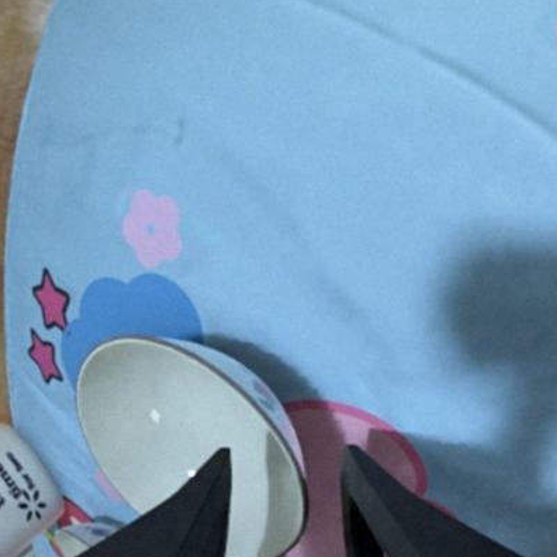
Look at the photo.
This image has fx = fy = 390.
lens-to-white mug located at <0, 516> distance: 7.4 inches
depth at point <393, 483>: 2.8 inches
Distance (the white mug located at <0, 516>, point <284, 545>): 8.9 inches
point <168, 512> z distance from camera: 2.3 inches
